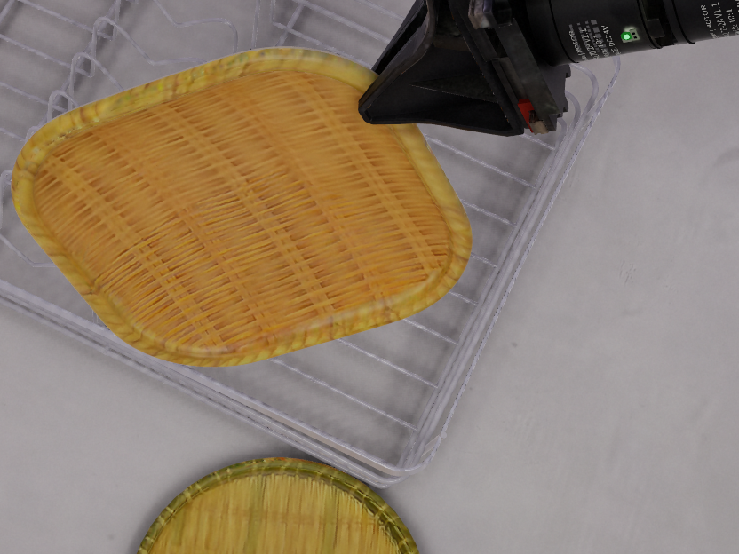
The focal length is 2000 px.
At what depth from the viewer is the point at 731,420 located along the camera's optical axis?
1269 millimetres

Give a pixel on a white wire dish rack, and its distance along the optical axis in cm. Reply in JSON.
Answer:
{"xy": [89, 330], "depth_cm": 117.5}

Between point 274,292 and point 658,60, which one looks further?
point 658,60

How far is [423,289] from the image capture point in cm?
103.9

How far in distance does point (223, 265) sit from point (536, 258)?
0.320 m

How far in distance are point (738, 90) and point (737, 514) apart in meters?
0.297

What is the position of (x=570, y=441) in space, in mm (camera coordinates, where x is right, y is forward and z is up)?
(126, 1258, -103)

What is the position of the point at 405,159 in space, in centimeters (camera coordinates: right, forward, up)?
(1.7, 96.9, 5.7)

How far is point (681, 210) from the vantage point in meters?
1.322

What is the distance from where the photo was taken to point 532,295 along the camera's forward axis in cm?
129.3

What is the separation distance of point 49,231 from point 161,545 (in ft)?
0.905

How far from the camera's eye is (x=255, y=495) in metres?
1.215

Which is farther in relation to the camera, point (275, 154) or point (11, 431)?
point (11, 431)

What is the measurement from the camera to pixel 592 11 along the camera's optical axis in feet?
2.741

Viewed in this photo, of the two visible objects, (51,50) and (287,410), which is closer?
(287,410)

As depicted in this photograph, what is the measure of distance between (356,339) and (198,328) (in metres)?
0.225

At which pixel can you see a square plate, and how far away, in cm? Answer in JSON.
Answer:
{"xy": [200, 265], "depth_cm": 104.0}

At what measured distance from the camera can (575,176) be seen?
1326 mm

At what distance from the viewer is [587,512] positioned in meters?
1.241
